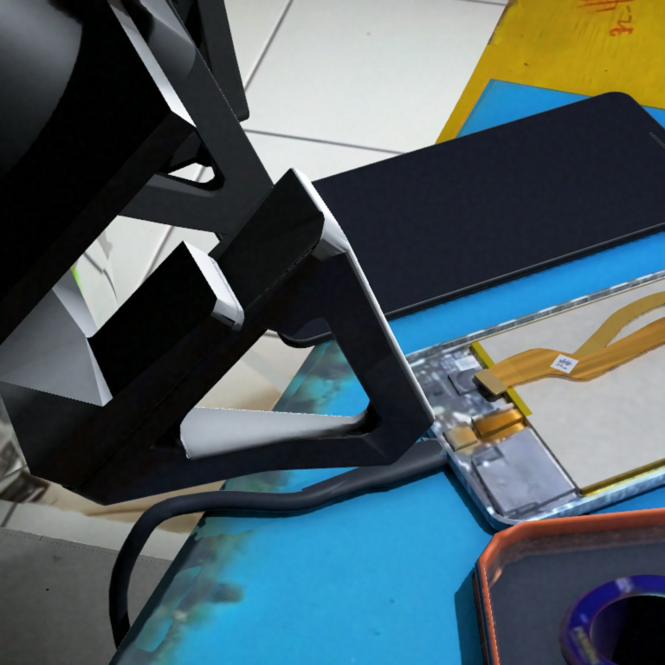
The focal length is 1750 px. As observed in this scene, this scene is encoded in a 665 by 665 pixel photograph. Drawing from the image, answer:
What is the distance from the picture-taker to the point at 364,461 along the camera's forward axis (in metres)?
0.355

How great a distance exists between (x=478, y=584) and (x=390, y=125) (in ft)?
4.608

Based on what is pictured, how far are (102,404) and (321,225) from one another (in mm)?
48

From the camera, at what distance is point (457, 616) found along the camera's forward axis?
46.6cm

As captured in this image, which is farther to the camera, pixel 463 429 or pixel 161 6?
pixel 463 429

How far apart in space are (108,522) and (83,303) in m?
1.123

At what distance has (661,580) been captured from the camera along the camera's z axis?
427 mm

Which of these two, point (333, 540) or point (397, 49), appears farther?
point (397, 49)

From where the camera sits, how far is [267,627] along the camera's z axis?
0.467 meters

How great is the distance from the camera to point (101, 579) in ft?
3.445

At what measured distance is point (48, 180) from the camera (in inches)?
11.83

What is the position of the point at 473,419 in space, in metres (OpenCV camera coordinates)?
(0.041, 0.025, 0.512)

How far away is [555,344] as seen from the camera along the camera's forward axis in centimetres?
53.5

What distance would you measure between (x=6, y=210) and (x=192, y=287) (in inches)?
1.43

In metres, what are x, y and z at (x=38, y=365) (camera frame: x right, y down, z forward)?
(-0.052, 0.006, 0.310)

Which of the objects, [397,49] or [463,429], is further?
[397,49]

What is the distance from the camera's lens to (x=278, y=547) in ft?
1.600
